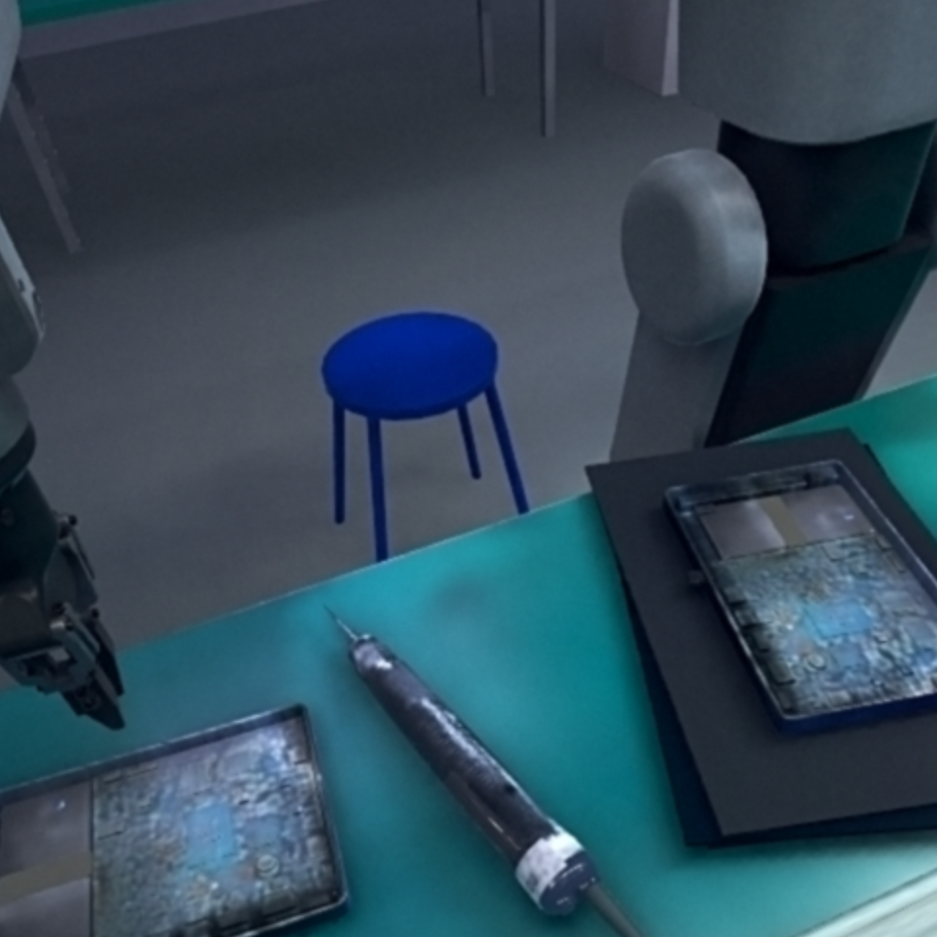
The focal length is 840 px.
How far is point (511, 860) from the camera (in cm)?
44.3
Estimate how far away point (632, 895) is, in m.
0.454
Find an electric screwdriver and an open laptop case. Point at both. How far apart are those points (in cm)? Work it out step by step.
Electric screwdriver: pixel (560, 867), depth ≈ 43.0 cm
Open laptop case: pixel (41, 924), depth ≈ 46.1 cm
Gap across the image ≈ 28.2 cm
Depth gap = 46.1 - 43.0 = 3.1 cm
Total distance = √(gap across the image² + depth gap²) = √(28.2² + 3.1²) = 28.4 cm
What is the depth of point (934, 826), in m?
0.452
